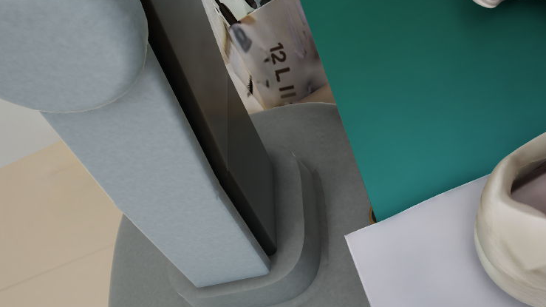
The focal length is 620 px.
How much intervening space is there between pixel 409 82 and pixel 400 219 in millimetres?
107

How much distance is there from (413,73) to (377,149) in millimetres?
64

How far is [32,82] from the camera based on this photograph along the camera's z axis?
1.484ft

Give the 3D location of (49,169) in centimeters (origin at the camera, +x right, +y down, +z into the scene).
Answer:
(-59.7, 4.3, 164.2)

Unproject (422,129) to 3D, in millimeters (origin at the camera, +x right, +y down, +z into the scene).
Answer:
(98, -16, 405)

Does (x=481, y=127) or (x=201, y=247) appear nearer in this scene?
(x=481, y=127)

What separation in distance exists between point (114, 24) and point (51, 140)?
4.463 ft

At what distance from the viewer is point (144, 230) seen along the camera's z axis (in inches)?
28.63

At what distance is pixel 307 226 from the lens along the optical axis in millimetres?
885

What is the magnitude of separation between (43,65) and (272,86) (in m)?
0.944

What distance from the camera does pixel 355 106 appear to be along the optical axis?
0.435 meters

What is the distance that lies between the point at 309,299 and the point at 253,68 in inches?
22.74

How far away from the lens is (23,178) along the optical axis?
1.664 metres

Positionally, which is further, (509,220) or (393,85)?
(393,85)

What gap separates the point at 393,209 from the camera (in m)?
0.383

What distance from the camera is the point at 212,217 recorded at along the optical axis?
2.317 feet

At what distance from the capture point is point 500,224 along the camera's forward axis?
0.911 ft

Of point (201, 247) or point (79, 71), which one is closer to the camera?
point (79, 71)

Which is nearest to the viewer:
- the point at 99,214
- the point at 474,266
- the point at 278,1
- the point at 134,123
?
the point at 474,266

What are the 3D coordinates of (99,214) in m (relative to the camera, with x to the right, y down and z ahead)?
(-0.420, 0.148, 1.490)

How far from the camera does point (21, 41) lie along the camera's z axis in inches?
16.44

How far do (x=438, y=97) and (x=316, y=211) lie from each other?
1.782 feet

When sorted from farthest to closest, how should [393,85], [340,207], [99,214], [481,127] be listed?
[99,214], [340,207], [393,85], [481,127]
